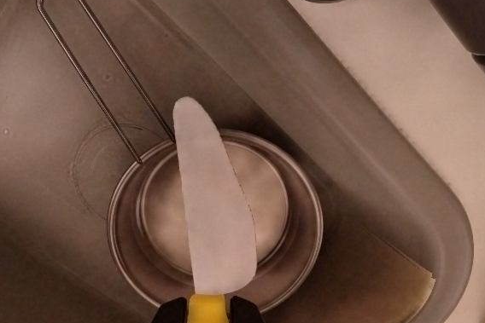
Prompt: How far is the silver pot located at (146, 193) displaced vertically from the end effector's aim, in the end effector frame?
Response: up 4.1cm

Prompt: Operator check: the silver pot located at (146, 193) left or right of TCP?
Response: left

